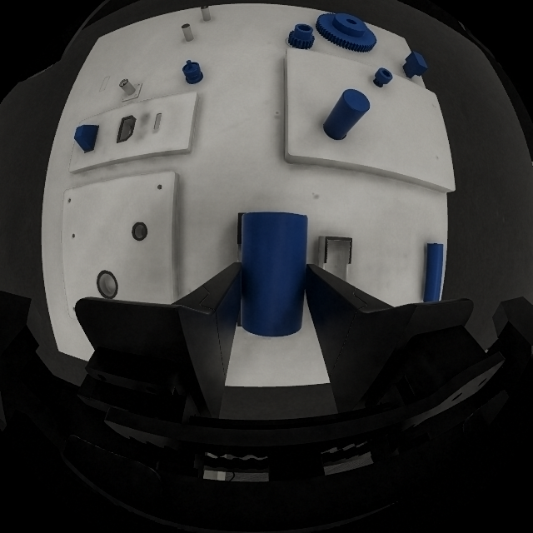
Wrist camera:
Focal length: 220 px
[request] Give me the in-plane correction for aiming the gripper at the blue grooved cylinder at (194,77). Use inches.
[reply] left by 2.1 in, up by 5.1 in
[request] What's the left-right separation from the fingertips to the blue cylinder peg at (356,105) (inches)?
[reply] right by 1.7 in
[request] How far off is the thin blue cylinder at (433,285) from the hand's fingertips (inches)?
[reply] 5.3 in
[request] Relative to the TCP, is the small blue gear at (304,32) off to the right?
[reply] yes
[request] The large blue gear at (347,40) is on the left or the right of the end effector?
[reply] right
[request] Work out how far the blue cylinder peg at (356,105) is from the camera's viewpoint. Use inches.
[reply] 3.2 in
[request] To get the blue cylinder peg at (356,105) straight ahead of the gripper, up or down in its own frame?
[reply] up
